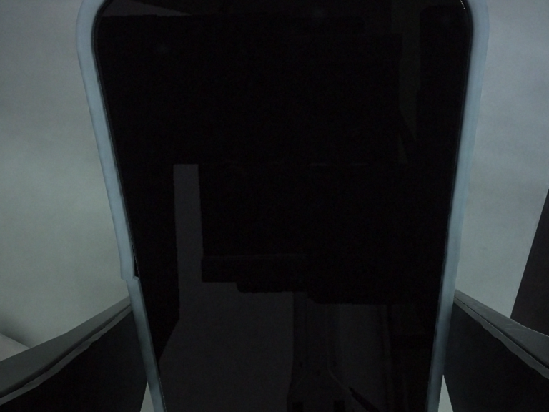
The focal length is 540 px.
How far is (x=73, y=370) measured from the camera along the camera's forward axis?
3.84 inches

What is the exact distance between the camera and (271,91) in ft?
0.338

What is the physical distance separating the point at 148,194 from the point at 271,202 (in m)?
0.026

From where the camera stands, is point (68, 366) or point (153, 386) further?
point (153, 386)

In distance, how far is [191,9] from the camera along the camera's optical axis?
0.097 m

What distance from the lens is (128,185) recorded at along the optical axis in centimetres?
11.4

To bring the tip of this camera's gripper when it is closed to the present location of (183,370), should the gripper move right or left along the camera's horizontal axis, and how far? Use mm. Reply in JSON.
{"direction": "left", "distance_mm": 27}

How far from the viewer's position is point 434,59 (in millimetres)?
99

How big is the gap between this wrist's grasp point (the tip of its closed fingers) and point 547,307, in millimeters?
225

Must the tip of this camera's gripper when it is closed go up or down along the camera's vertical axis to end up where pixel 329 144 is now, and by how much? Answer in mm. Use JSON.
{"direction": "up", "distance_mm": 33}

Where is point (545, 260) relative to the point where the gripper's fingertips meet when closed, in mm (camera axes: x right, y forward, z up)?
(151, 169, -10)

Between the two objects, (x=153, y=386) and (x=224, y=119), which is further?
(x=153, y=386)

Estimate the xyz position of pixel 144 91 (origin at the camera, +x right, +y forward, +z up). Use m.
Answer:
(-0.025, 0.104, 0.022)

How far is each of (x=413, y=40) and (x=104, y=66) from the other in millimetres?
57

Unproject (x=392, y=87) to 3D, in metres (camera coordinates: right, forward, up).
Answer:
(0.022, 0.102, 0.022)

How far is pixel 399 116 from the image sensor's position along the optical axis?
0.343 ft

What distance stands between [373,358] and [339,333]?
1.2 cm

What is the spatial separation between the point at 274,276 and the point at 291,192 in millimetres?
22

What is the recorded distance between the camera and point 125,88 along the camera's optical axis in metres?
0.104

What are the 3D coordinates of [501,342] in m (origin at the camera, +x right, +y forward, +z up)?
(0.041, 0.098, -0.025)

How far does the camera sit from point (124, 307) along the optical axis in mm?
131

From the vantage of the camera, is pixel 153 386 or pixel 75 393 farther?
pixel 153 386

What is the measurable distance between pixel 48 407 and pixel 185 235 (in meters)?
0.044

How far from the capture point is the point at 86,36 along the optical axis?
0.325ft

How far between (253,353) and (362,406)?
1.30 inches
